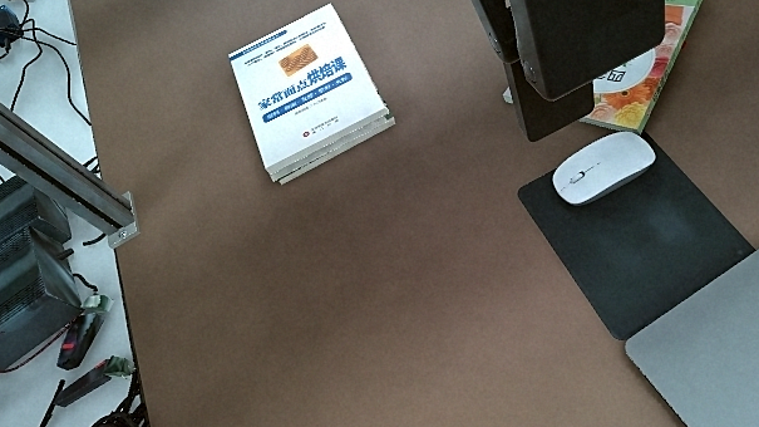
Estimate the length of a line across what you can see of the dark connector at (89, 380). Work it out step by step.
Real size ≈ 9.3 cm
Edge pixels: (56, 397), (130, 360)
Size in pixels = √((130 − 56)² + (397 − 360)²) = 83 px
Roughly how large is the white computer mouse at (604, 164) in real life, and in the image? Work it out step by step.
Real size ≈ 11.3 cm
Edge pixels: (557, 191), (647, 142)
Size in pixels = √((647 − 557)² + (191 − 142)²) = 102 px
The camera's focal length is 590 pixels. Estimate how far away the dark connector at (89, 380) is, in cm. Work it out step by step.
Depth = focal length × real size / size in pixels = 590 × 9.3 / 83 = 66.1 cm
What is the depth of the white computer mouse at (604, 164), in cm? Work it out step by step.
Depth = focal length × real size / size in pixels = 590 × 11.3 / 102 = 65.4 cm
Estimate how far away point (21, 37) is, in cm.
111.9
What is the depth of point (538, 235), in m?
0.65
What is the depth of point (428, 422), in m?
0.57
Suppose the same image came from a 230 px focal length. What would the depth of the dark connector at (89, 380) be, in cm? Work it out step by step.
Depth = focal length × real size / size in pixels = 230 × 9.3 / 83 = 25.8 cm
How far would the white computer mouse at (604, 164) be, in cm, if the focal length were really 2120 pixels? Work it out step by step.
Depth = focal length × real size / size in pixels = 2120 × 11.3 / 102 = 234.9 cm
